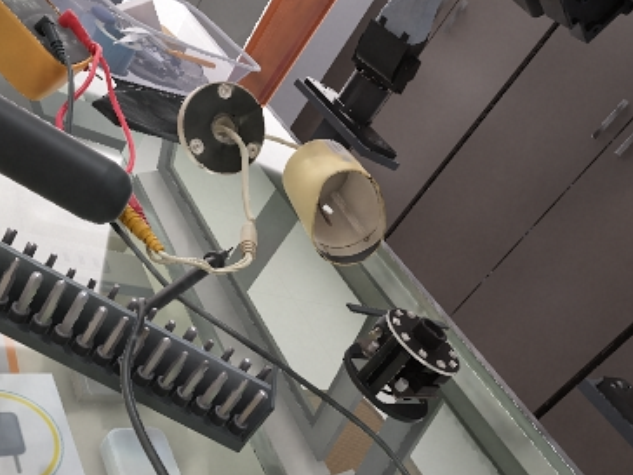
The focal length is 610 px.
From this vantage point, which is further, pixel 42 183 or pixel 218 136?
pixel 218 136

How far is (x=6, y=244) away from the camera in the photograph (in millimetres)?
216

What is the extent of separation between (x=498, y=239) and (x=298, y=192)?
1.860 meters

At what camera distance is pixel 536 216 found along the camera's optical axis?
212.3 centimetres

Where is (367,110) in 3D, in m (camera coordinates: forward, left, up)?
(0.906, -0.073, 0.185)

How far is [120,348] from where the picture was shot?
0.760ft

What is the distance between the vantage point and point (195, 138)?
44.2 centimetres

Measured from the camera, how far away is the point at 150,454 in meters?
0.189

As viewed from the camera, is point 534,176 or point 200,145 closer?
point 200,145

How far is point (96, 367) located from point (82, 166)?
109 mm

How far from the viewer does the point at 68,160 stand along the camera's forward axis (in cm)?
28.5

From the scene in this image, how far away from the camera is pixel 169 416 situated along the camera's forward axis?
23.1 cm

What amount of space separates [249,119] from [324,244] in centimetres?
11.1

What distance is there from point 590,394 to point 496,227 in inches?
66.56

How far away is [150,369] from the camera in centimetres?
22.6

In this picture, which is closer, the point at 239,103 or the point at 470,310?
the point at 239,103

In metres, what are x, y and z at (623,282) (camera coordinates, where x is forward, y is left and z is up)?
(1.888, -0.925, -0.140)
